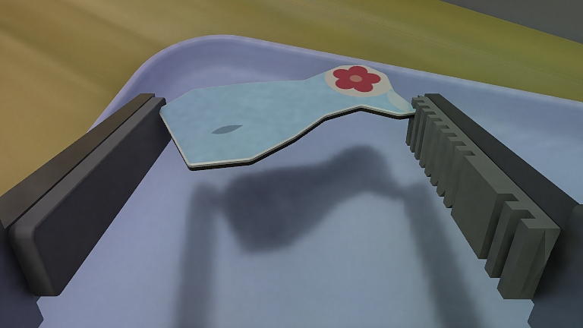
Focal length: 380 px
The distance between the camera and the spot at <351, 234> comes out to 11 centimeters.
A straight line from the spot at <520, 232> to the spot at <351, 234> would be 7 centimeters long.
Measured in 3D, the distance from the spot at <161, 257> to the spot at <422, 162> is 8 centimeters.
